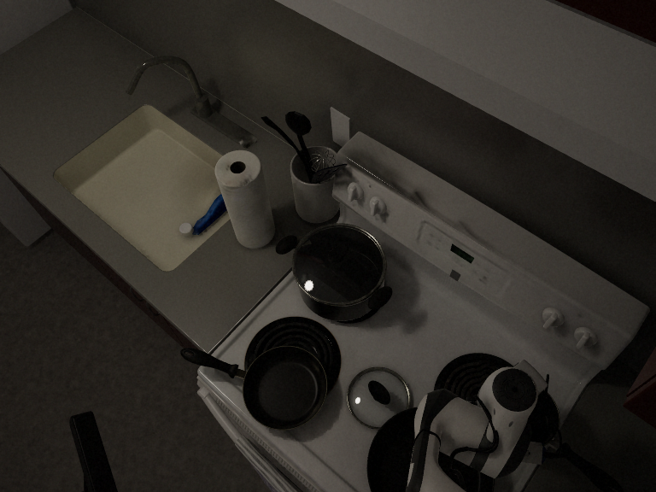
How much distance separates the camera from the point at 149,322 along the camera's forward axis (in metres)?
2.471

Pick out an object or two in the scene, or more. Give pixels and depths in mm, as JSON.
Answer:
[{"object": "white paper towel roll", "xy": [243, 188], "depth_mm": 1342}, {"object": "black frying pan", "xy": [275, 401], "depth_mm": 1343}, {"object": "large black pot", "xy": [343, 310], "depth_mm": 1377}, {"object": "small black pot", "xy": [566, 451], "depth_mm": 1157}, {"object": "large glass lid", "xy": [326, 258], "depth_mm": 1384}]

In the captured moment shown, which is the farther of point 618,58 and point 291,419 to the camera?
point 291,419

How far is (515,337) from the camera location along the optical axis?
1.406 metres

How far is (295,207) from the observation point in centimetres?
161.7

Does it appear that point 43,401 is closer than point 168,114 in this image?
No

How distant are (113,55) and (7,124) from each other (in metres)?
0.425

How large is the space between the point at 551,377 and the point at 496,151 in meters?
0.571

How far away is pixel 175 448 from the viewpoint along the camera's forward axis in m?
2.193

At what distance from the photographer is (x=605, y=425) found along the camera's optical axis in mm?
1290

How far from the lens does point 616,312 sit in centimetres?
114.7

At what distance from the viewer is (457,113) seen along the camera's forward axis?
1.161 m

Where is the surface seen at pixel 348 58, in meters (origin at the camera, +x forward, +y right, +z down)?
(1.276, 0.046, -0.417)

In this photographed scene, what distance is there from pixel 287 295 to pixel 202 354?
0.916 ft

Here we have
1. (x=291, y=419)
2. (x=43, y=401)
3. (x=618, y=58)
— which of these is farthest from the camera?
(x=43, y=401)

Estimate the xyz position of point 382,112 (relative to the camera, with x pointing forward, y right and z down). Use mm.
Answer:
(1329, 126, -309)

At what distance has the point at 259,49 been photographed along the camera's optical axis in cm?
150.1

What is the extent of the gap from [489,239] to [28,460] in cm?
196.0
